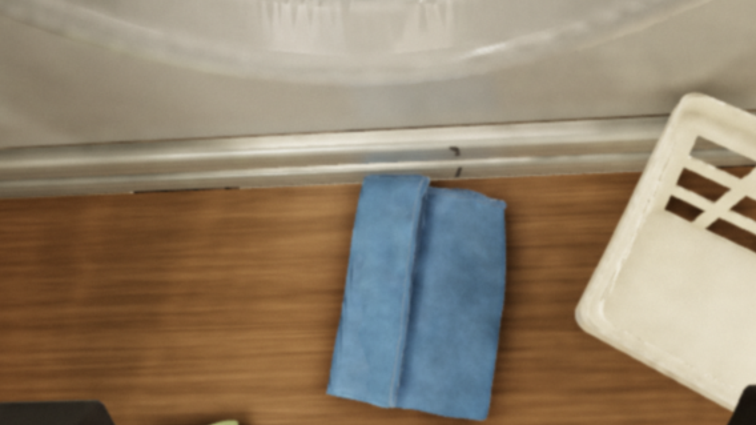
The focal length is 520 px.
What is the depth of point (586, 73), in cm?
18.4
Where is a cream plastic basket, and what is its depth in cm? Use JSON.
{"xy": [679, 328], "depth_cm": 23.1}
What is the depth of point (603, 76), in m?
0.186
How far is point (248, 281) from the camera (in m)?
0.247
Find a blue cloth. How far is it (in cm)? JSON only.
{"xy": [446, 249], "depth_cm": 23.4}
